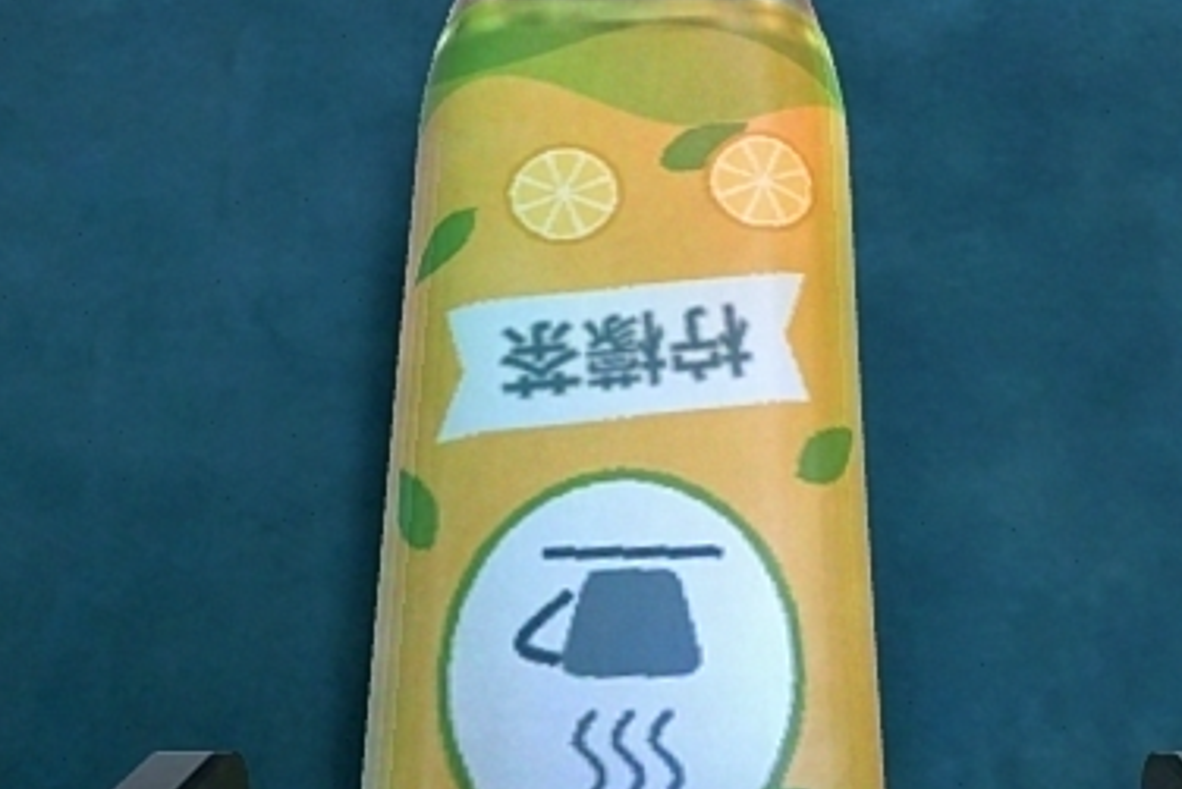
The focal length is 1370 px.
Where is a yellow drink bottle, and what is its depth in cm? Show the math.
Location: (564, 309)
Opposite edges: (383, 534), (866, 534)
Apparent span = 866 - 383 = 483 px
Actual span: about 5.7 cm
Distance from the camera = focal length * actual span / apparent span = 1370 * 5.7 / 483 = 16.2 cm
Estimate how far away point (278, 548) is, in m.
0.215
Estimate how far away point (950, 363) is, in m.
0.231
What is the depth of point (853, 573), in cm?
15.9
